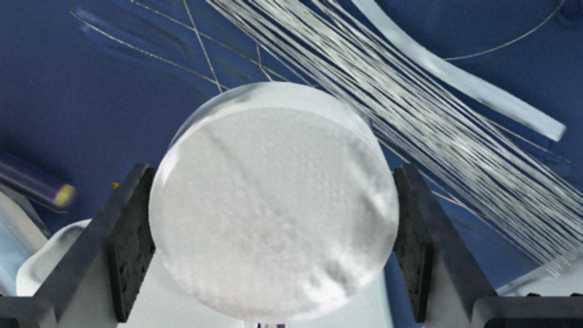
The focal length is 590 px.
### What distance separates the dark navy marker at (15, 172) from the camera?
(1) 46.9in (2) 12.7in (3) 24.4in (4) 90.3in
(2)

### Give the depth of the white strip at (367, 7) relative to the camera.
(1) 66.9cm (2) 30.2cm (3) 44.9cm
(2)

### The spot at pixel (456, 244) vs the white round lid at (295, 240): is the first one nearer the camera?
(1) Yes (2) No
(1)

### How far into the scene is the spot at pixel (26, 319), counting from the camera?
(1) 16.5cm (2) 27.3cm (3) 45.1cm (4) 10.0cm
(4)

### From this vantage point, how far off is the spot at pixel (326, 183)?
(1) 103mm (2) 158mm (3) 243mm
(2)

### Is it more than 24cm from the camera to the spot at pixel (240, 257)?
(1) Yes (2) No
(2)

